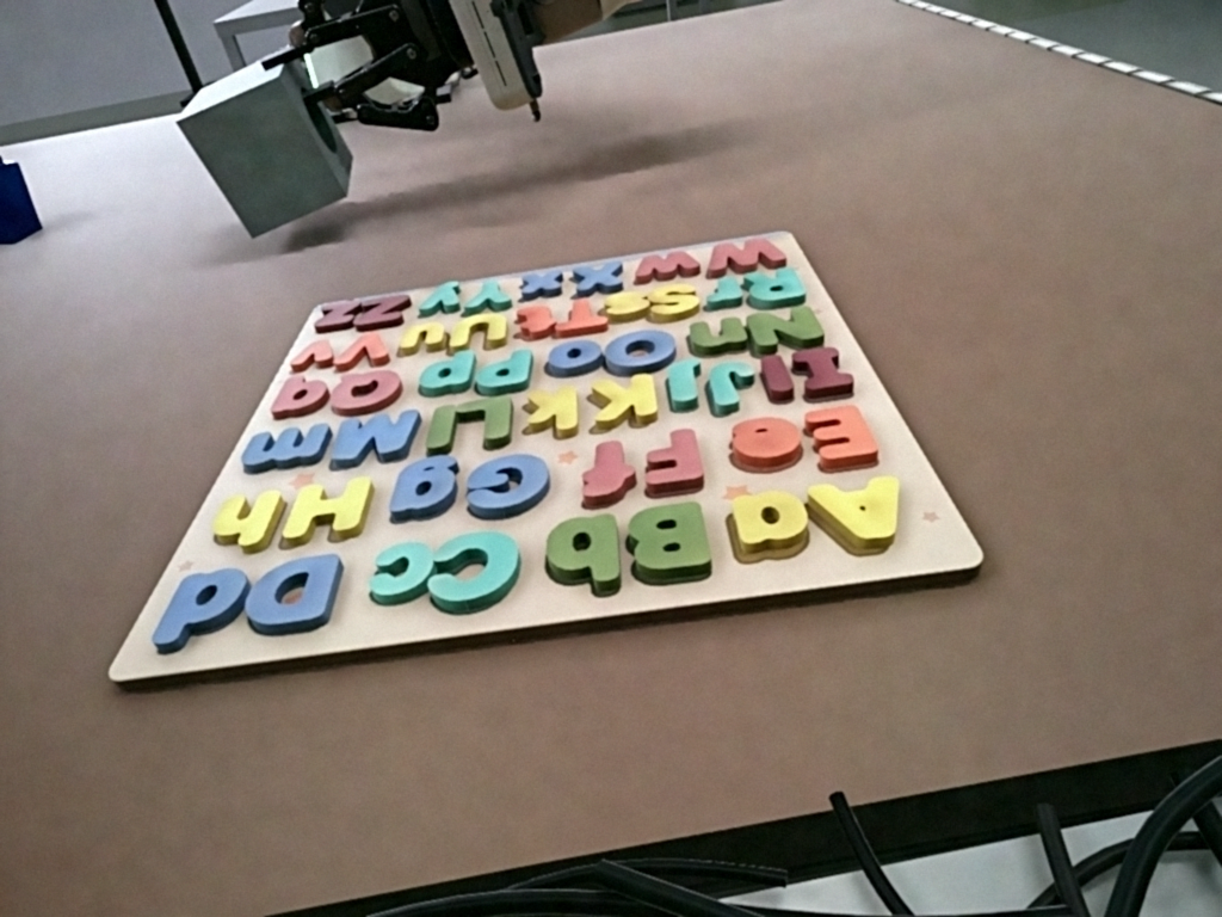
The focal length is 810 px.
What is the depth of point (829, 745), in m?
0.224
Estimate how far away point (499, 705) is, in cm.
25.2
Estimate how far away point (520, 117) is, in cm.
84.9
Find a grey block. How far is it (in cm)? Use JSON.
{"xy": [271, 172], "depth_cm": 58.0}
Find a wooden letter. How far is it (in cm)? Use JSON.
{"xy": [779, 387], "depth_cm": 34.7}
